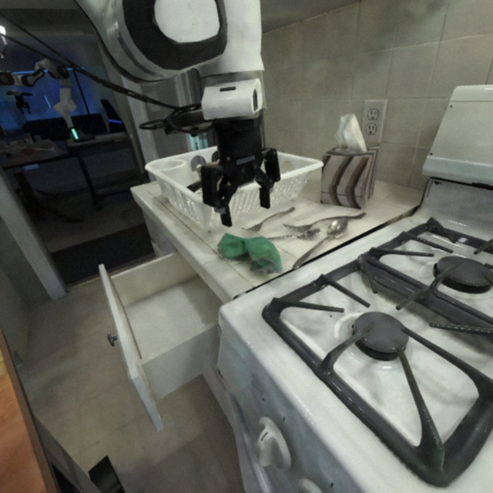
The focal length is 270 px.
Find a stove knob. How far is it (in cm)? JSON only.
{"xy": [270, 452], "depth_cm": 31.4}
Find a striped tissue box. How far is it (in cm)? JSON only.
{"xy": [340, 169], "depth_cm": 65.6}
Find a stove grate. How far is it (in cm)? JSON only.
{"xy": [434, 457], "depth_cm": 22.6}
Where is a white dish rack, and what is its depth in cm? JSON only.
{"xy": [171, 180], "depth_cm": 65.4}
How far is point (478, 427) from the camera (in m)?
0.26
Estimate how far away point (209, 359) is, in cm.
53.4
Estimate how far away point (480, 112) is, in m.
0.50
